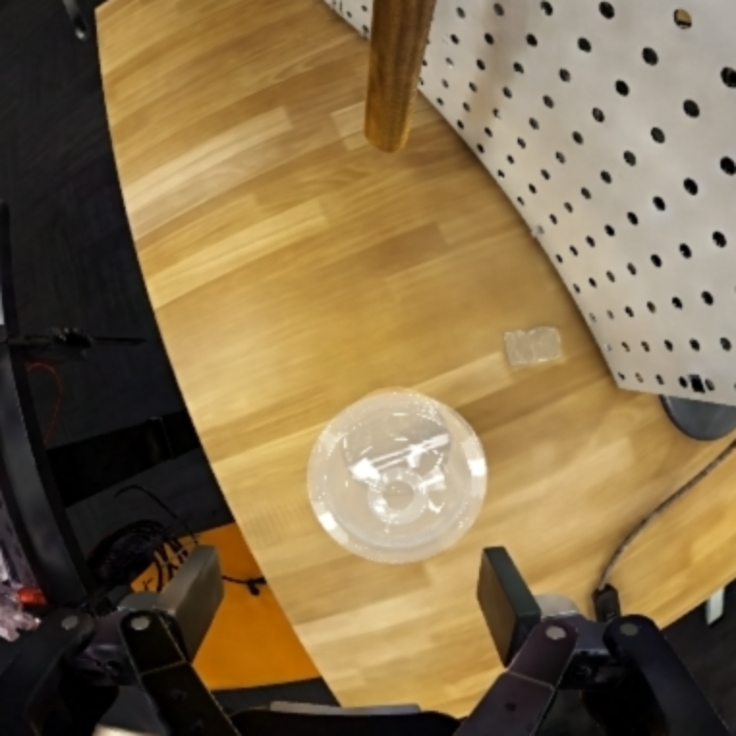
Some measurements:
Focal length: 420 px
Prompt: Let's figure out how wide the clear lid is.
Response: Best guess: 91 mm.

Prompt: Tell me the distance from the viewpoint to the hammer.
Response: Roughly 154 mm from the viewpoint.

